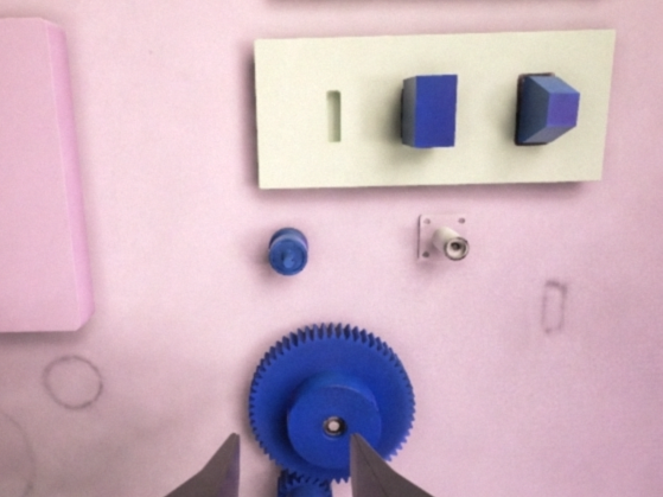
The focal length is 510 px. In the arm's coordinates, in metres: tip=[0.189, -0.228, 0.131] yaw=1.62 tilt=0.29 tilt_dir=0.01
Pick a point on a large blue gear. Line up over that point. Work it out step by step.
Large blue gear: at (365, 383)
Where the gripper would land: (293, 389)
Offset right in the image ≈ 0.027 m
Offset up in the image ≈ 0.002 m
Image right, in the arm's axes = (cos(yaw), sin(yaw)) = (cos(1.62), sin(1.62)) = (-0.049, 0.999)
Image up, in the arm's axes = (-sin(yaw), cos(yaw)) = (-0.999, -0.049)
Move = offset right × image right + offset up × image up = 0.027 × (-0.049, 0.999) + 0.002 × (-0.999, -0.049) = (-0.003, 0.027) m
Goal = tip + move = (0.189, -0.228) + (-0.003, 0.027) = (0.186, -0.201) m
Length of the move = √((-0.003)² + 0.027²) = 0.027 m
Already lined up (within 0.02 m)? 0.027 ≥ 0.02, so no
